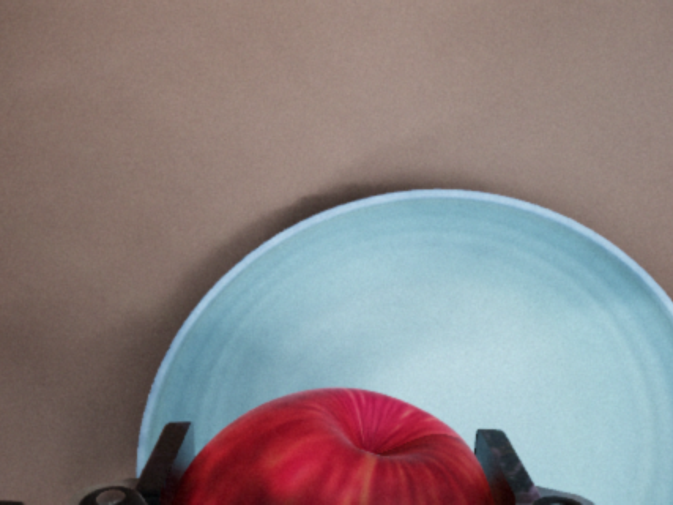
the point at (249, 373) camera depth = 27 cm
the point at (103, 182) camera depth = 27 cm
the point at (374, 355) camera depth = 27 cm
